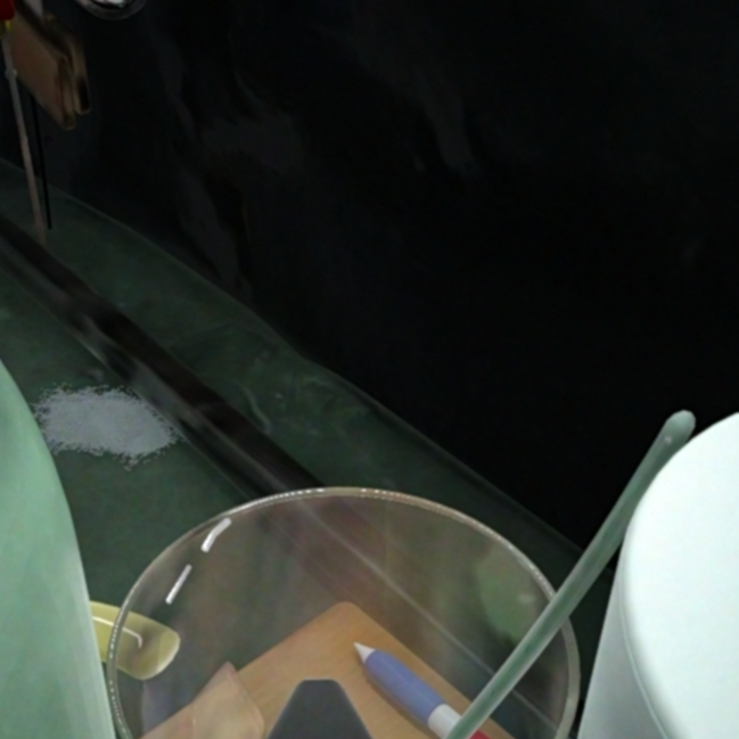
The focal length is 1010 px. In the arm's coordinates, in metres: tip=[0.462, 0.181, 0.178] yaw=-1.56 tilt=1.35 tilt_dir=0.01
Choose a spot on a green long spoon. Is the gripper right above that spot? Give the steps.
Green long spoon: pixel (658, 456)
Where the gripper would land: below the picture
Gap right in the picture ≈ 0.041 m
Gap up in the picture ≈ 0.025 m
Picture right, in the arm's axes = (cos(yaw), sin(yaw)) = (cos(-1.56), sin(-1.56)) = (0.011, -1.000)
Picture up, in the arm's axes = (-sin(yaw), cos(yaw)) = (1.000, 0.011)
Move = gap right · picture right + gap up · picture up = 0.041 · (0.011, -1.000) + 0.025 · (1.000, 0.011) = (0.025, -0.041) m
New position = tip + move = (0.462, 0.181) + (0.025, -0.041) = (0.487, 0.140) m
Distance to move = √(0.025² + (-0.041)²) = 0.048 m
Lined up (within 0.02 m)? 0.048 ≥ 0.02, so no
